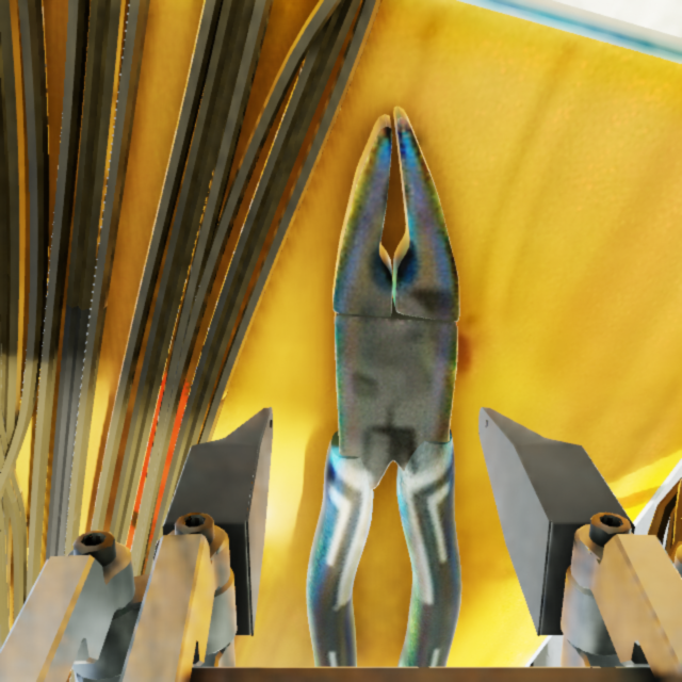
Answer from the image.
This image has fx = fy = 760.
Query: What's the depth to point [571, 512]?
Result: 0.11 m
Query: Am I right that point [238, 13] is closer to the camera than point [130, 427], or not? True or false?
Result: true
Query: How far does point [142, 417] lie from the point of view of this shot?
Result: 0.21 m
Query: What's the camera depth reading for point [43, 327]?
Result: 0.20 m
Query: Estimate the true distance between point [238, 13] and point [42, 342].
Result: 0.10 m
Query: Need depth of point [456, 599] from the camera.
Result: 0.24 m
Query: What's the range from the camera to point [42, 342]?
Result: 0.20 m
